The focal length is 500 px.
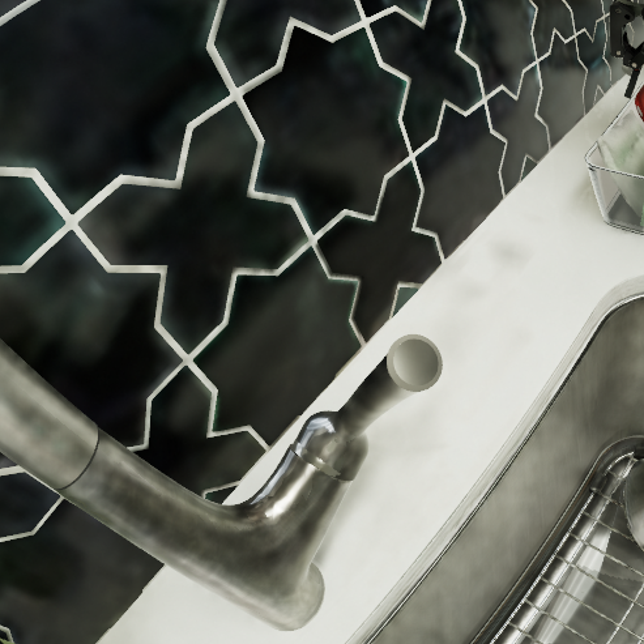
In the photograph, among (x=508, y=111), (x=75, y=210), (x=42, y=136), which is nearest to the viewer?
(x=42, y=136)

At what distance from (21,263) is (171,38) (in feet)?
0.420

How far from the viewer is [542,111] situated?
0.452 metres

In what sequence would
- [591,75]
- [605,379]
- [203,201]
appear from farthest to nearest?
[591,75]
[605,379]
[203,201]

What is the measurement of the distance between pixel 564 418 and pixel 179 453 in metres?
0.274

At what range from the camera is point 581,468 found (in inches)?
16.31

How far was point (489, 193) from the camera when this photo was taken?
1.415 ft

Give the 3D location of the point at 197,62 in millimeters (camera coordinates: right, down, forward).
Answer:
(-64, -134, 227)

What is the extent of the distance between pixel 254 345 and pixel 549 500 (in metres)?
0.281

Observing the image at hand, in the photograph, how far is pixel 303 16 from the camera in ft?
0.834

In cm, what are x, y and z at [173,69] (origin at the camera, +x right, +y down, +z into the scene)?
(-7.4, -12.7, 22.0)

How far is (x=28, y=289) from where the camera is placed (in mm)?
207

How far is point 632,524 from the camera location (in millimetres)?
363

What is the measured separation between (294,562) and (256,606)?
32 mm

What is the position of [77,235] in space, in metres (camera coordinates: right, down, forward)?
(-0.116, -0.044, 0.216)

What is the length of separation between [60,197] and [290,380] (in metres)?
0.195

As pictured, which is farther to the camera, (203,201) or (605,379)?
(605,379)

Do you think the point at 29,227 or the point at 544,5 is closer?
the point at 29,227

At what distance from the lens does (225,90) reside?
9.54 inches

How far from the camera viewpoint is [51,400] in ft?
0.466

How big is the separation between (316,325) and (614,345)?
24.5 cm

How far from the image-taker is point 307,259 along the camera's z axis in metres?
0.317

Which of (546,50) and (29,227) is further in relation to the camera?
(546,50)
